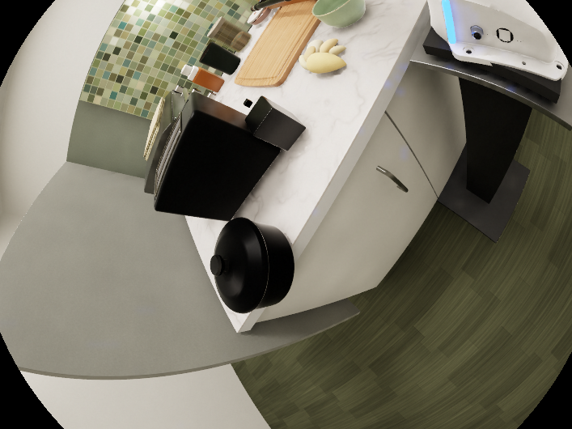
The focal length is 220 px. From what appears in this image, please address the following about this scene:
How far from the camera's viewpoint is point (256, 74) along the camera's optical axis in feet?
1.65

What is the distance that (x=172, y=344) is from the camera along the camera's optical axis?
1.048 feet

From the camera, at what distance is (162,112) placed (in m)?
0.51

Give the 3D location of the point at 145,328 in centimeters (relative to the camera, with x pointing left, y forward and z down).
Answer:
(26.8, 31.4, 21.7)

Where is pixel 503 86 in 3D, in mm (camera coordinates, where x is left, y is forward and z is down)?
(-272, 136, -159)

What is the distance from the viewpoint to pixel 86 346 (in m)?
0.20

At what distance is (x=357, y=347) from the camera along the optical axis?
1.08 metres

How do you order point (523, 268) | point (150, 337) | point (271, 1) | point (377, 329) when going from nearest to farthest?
point (150, 337), point (271, 1), point (523, 268), point (377, 329)

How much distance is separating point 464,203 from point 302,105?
0.92 metres

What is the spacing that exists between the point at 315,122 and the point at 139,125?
77.9cm

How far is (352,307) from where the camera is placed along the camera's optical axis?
727 millimetres

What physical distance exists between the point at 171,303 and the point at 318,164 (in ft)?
1.36

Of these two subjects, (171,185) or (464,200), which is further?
(464,200)

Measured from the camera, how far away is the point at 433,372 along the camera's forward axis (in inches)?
28.54

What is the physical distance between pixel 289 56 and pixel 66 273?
69.6cm

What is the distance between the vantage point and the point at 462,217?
30.87 inches

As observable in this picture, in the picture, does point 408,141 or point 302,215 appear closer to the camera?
point 302,215
